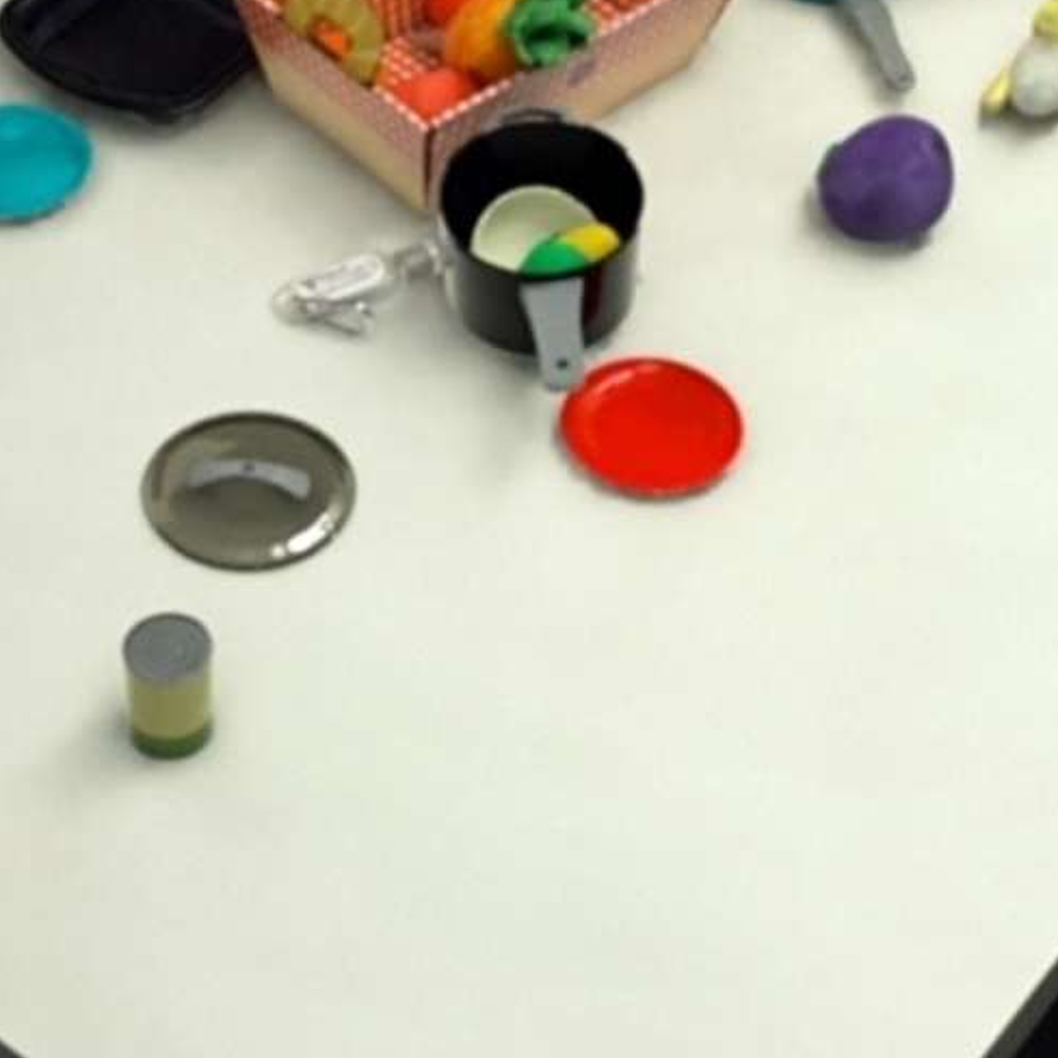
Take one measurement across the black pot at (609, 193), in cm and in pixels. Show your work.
Real span ≈ 13.4 cm
Edge pixels: (473, 336), (605, 133)
Span in pixels = √((605 - 473)² + (336 - 133)²) = 242 px
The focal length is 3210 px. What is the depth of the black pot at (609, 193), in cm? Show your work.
Depth = focal length · real span / span in pixels = 3210 · 13.4 / 242 = 177.7 cm
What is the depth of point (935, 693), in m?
1.627
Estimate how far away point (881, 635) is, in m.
1.653
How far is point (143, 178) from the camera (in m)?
1.876
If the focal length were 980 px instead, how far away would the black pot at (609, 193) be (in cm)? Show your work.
Depth = focal length · real span / span in pixels = 980 · 13.4 / 242 = 54.3 cm
